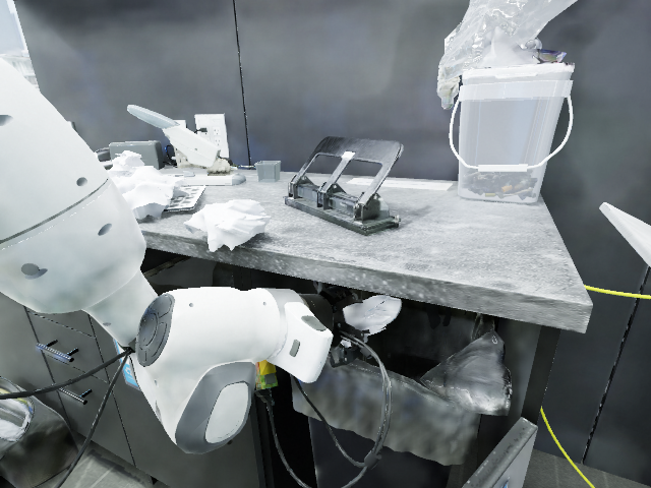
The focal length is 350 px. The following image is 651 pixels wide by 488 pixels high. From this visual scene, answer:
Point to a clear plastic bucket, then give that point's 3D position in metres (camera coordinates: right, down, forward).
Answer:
[521, 114], at (0.361, -0.239, 0.636)

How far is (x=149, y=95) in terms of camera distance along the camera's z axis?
1.32 meters

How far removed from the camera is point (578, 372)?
3.200ft

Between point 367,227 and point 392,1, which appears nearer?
point 367,227

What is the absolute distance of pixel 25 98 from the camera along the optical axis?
21.9cm

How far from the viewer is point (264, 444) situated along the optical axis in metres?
0.72

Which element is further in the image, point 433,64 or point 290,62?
point 290,62

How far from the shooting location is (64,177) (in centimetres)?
22.9

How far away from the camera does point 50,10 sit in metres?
1.39

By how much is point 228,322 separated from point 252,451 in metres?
0.50

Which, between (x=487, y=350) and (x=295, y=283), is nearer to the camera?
(x=487, y=350)

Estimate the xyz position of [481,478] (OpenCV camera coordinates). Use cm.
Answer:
(16.4, 24.6, 36.2)

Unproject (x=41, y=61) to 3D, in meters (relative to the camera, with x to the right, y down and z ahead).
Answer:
(-1.252, -0.804, 1.520)

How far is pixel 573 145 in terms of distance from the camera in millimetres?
810

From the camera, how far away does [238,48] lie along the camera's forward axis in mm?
1098

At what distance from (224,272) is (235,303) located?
0.78 meters

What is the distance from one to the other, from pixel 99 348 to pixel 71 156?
2.633ft

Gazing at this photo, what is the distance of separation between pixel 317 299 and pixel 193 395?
19.5cm
